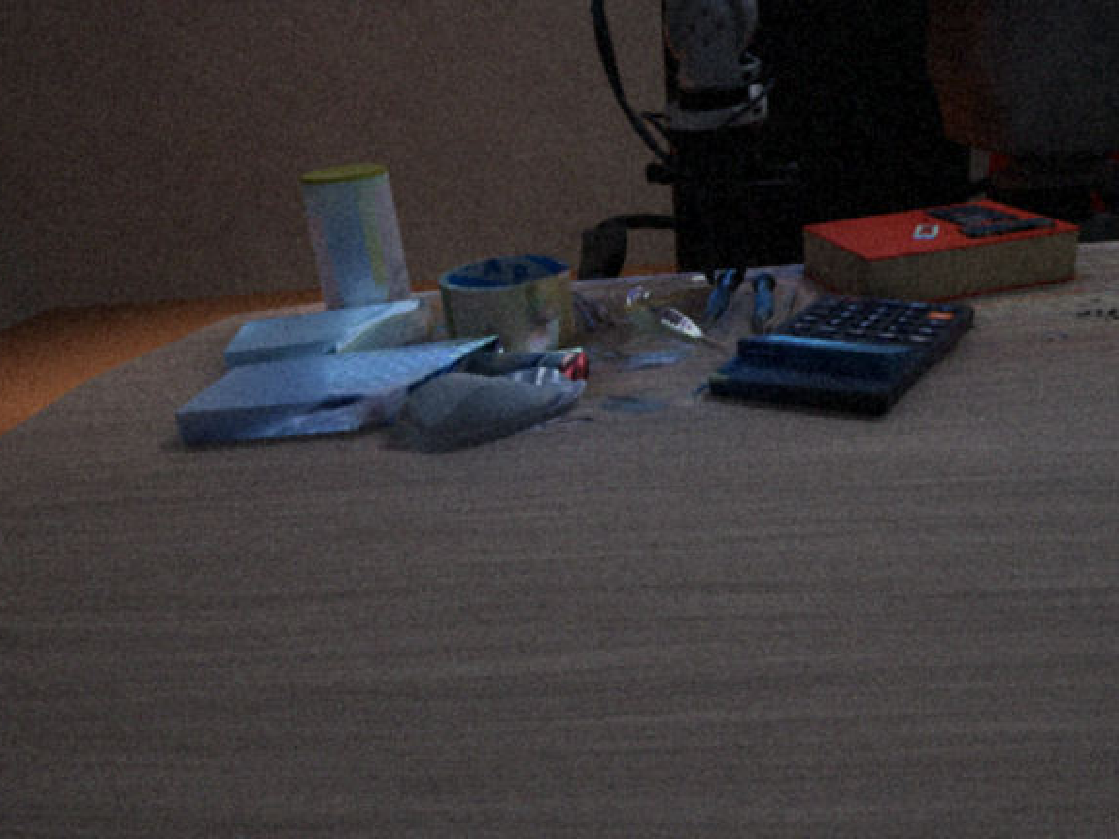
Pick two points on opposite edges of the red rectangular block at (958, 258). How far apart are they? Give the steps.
Physical size ≈ 19.1 cm
Opposite edges: (804, 247), (1076, 267)
Apparent size = √((1076 - 804)² + (267 - 247)²) = 273 px
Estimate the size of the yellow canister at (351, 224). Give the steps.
Physical size ≈ 10.6 cm
Opposite edges: (341, 167), (367, 304)
Apparent size = √((367 - 341)² + (304 - 167)²) = 139 px
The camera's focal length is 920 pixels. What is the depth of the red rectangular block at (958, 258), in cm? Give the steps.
Distance = focal length · physical size / apparent size = 920 · 19.1 / 273 = 64.4 cm
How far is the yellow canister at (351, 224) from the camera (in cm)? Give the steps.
Distance = focal length · physical size / apparent size = 920 · 10.6 / 139 = 70.2 cm
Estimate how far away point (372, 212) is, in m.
0.675
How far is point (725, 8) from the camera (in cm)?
57.0
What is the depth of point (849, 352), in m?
0.507
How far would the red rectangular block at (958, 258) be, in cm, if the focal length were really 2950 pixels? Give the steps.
Distance = focal length · physical size / apparent size = 2950 · 19.1 / 273 = 206.4 cm
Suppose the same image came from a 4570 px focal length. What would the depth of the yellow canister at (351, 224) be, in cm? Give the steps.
Distance = focal length · physical size / apparent size = 4570 · 10.6 / 139 = 348.5 cm
